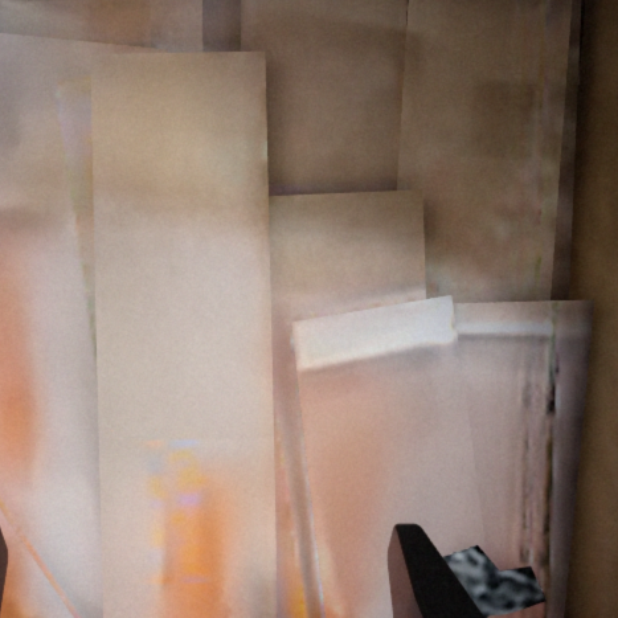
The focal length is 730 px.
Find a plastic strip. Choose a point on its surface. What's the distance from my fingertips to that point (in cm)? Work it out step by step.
Where the fingertips would meet: pixel (197, 539), depth ≈ 12.3 cm
Plastic strip: pixel (216, 479), depth ≈ 19.1 cm
Ahead = object depth − fingertip depth = 19.1 − 12.3 = 6.8 cm
Right of the fingertips ≈ 0.2 cm
Down from the fingertips ≈ 0.7 cm
Distance = √(ahead² + right² + down²) = √(6.8² + 0.2² + 0.7²) = 6.8 cm
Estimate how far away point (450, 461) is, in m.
0.20
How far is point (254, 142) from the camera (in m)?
0.19
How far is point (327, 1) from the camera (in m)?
0.20
